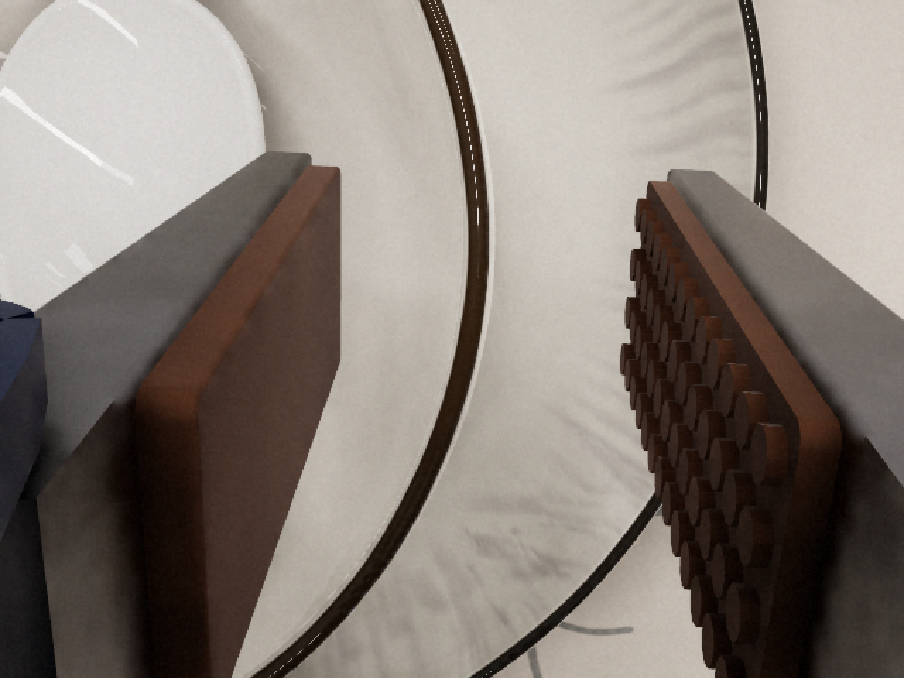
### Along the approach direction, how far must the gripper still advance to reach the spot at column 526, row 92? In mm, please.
72 millimetres

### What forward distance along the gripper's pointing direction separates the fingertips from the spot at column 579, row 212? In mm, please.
63 millimetres

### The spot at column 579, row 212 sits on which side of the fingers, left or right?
right

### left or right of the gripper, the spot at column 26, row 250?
left

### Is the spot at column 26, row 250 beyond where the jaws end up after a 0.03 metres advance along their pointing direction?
yes

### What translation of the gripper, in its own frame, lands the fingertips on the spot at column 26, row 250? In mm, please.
left 64 millimetres; down 10 millimetres; forward 42 millimetres

